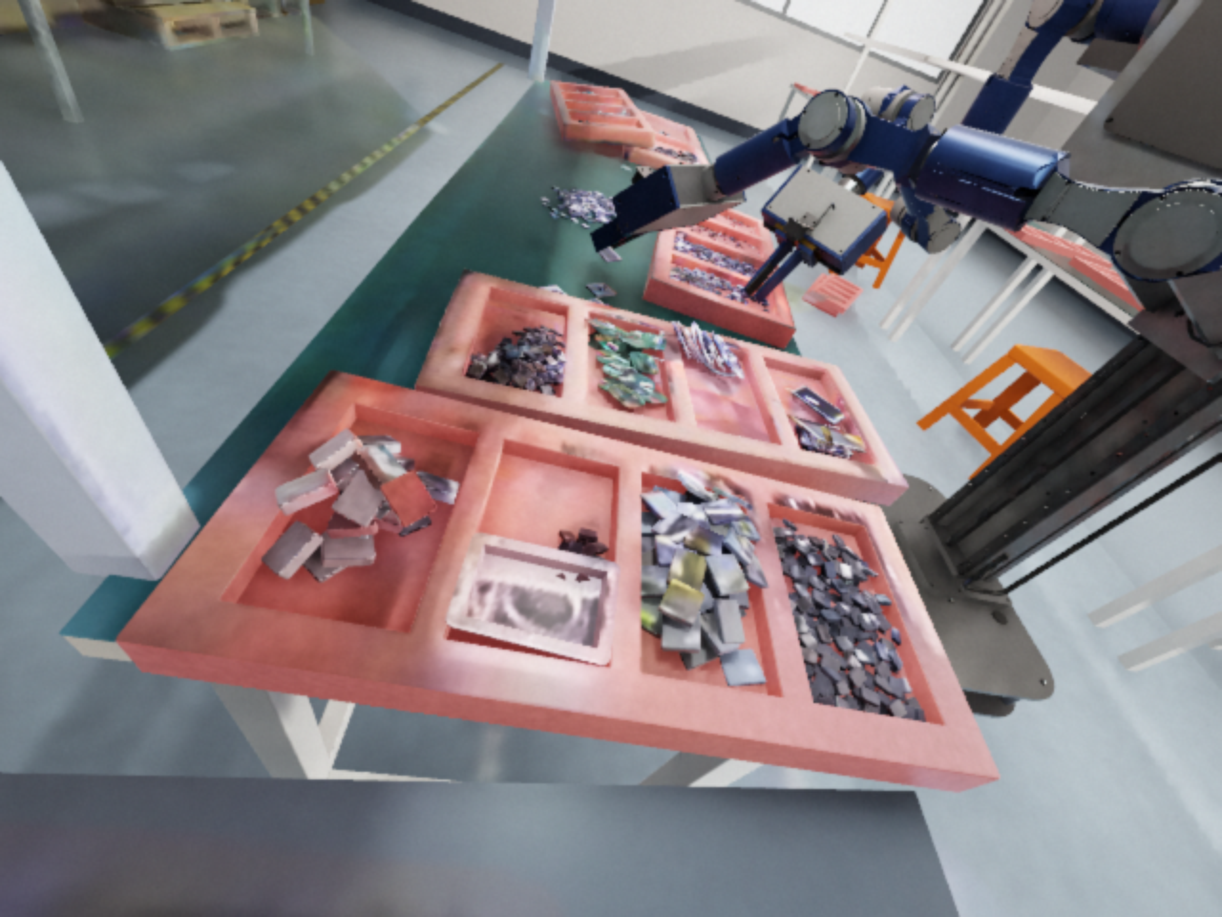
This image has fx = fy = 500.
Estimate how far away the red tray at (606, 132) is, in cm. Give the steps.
Real size: about 22.4 cm
Edge pixels: (553, 110), (645, 118)
Apparent size = sqrt((645 - 553)^2 + (118 - 110)^2) = 92 px
Distance = focal length * real size / apparent size = 500 * 22.4 / 92 = 121.7 cm
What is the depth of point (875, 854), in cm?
30.6
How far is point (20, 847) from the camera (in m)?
0.212
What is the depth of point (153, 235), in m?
1.618
